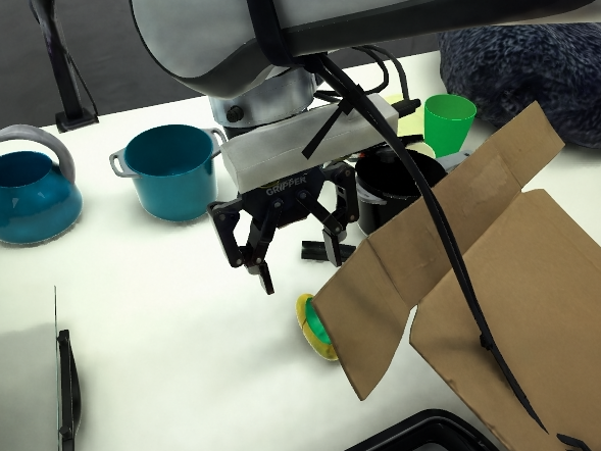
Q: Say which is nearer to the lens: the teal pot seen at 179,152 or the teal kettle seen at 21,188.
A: The teal kettle
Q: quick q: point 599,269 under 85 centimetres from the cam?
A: Yes
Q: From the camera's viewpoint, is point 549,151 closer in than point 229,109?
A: No
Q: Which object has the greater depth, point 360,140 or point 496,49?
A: Point 496,49
